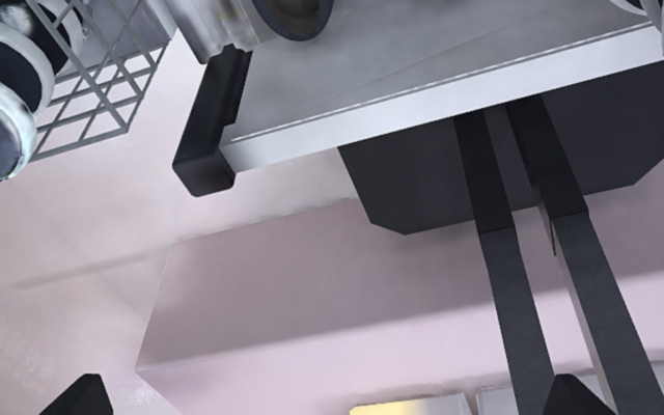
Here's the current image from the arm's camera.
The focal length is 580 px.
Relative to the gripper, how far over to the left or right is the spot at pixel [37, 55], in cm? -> 19.7 left
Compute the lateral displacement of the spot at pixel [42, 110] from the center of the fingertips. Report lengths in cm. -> 20.8 left
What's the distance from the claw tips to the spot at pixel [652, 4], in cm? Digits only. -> 18.2
